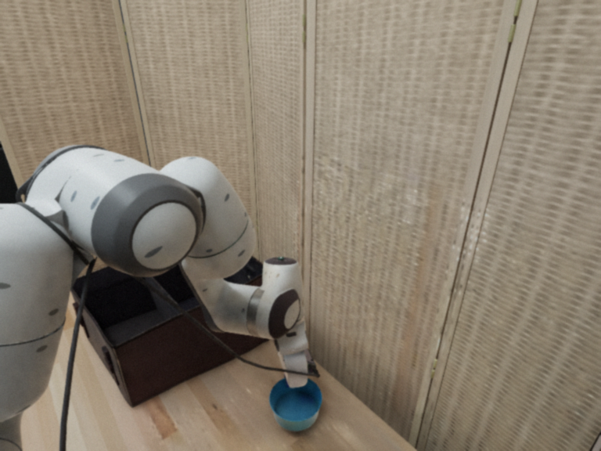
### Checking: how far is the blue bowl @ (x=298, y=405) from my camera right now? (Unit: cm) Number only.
83.6

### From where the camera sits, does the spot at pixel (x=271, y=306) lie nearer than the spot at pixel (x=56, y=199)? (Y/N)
N.

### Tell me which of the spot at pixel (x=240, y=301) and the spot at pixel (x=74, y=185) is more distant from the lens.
spot at pixel (x=240, y=301)

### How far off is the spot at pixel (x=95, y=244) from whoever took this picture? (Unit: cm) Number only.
32.9

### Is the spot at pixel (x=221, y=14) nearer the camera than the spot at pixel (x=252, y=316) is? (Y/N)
N.

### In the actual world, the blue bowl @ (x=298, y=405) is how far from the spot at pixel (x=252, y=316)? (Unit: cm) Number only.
30.7

